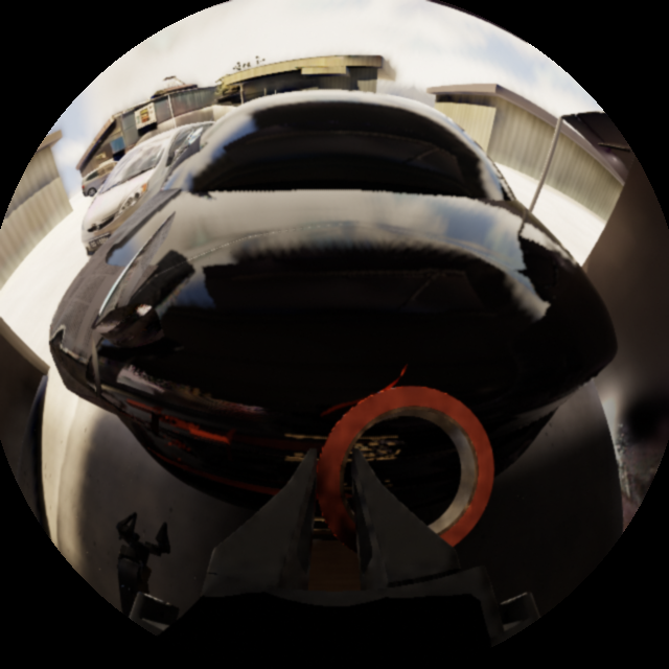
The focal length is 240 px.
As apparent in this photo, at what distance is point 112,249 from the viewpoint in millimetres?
337

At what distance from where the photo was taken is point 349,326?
0.707 ft

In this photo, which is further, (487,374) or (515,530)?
(515,530)

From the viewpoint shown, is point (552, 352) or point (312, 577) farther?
point (312, 577)

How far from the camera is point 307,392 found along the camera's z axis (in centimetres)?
18.2

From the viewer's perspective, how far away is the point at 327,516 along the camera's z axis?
0.306 feet

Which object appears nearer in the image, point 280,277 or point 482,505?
point 482,505

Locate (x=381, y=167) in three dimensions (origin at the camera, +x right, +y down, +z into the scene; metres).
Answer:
(0.117, -0.418, 0.498)

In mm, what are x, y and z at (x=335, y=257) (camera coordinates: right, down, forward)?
(1, -91, 277)

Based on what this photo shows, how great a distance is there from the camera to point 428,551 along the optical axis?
0.040 metres

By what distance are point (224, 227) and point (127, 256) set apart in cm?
20.0

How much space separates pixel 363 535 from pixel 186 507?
4.614 ft

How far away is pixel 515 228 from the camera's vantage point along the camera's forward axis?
40.2 cm

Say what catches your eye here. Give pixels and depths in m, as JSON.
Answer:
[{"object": "orange tape roll", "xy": [419, 397], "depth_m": 0.124}]

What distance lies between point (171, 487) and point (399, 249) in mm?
1517

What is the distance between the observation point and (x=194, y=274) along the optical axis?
253 mm

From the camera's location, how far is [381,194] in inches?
16.61

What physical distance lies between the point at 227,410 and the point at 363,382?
112 millimetres
